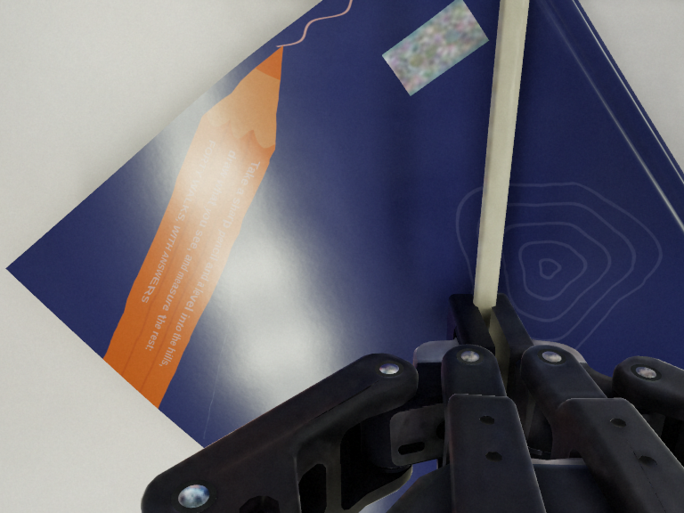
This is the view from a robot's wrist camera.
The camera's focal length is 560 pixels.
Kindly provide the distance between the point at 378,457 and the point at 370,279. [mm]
~71 mm
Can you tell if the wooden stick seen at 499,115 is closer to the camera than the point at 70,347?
yep
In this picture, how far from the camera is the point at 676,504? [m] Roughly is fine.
~0.07 m
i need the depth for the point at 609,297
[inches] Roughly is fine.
~7 in
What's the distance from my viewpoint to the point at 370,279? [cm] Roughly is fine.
~18 cm
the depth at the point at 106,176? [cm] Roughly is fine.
~22 cm
